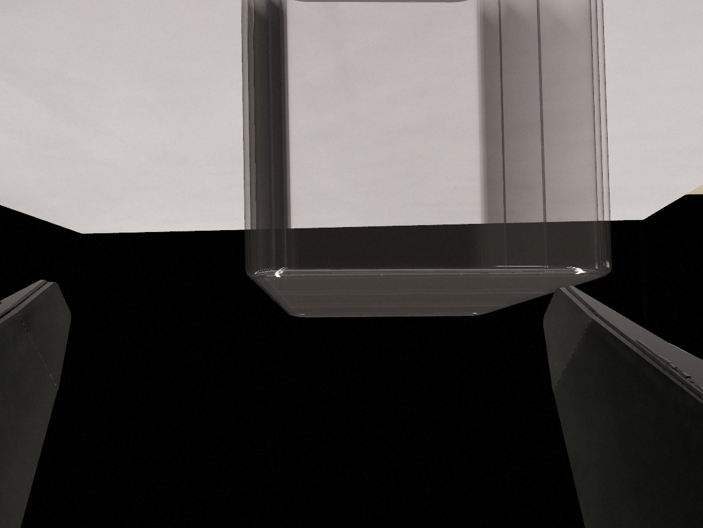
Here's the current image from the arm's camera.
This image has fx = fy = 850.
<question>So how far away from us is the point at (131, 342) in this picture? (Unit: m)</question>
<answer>approx. 1.50 m</answer>
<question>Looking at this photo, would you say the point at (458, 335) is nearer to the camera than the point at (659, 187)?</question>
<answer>no</answer>
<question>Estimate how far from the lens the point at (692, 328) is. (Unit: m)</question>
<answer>approx. 1.39 m</answer>
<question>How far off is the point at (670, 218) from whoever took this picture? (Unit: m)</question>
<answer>approx. 1.43 m</answer>
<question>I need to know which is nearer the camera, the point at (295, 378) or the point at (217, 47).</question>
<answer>the point at (217, 47)</answer>
